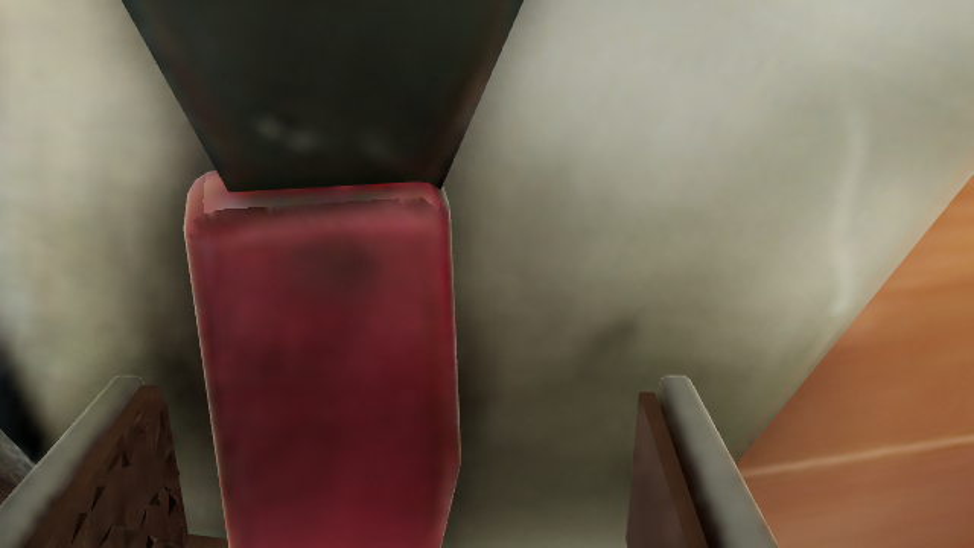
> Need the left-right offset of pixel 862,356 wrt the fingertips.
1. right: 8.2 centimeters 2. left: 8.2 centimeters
1.
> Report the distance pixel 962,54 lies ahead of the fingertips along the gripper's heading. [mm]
23 millimeters
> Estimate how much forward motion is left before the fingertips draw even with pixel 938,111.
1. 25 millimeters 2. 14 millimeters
1.
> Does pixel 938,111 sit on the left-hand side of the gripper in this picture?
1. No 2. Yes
1.
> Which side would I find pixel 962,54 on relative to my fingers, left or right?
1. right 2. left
1.
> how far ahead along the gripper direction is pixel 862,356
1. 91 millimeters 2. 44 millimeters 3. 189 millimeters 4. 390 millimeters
2.
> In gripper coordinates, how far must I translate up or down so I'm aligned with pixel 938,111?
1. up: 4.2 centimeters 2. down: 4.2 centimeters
1.
